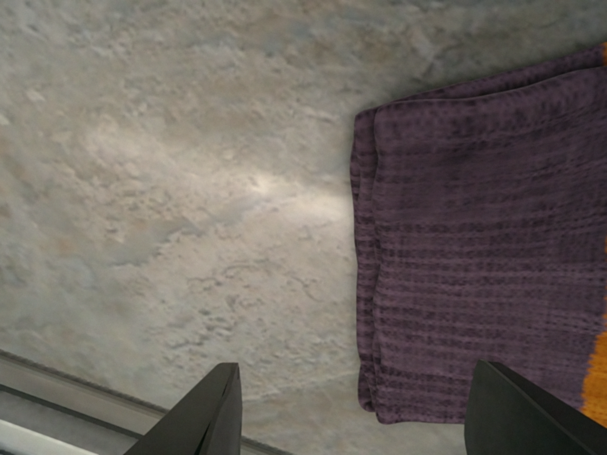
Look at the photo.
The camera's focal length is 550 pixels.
does pixel (80, 49) sit closer to the lens than pixel (478, 179) does
Nope.
does pixel (208, 410) sit closer to the lens than pixel (275, 75) does
Yep.
does pixel (390, 32) sit closer to the lens than pixel (165, 275) does
Yep.
Pixel (335, 180) — depth? Use cm. Number only.
11.9
Q: distance between pixel (208, 410) and pixel (335, 180)? Use cm. Number only.
6.8
Next, the distance between pixel (390, 32) and pixel (80, 49). Use cm. Number only.
6.5
